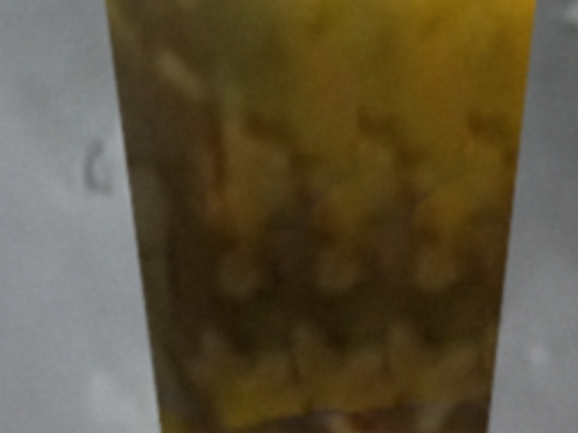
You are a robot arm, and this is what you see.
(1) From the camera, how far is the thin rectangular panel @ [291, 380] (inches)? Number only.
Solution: 5.7
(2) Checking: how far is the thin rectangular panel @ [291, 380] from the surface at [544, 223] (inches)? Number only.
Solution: 6.8
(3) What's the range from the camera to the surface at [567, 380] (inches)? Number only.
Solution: 11.8
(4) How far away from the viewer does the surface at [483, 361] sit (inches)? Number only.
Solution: 5.6
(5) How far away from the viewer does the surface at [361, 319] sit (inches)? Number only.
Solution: 5.6
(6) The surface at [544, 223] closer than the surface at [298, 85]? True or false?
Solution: False
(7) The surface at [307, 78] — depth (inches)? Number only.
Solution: 5.4
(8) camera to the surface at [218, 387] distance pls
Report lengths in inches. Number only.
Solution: 5.7
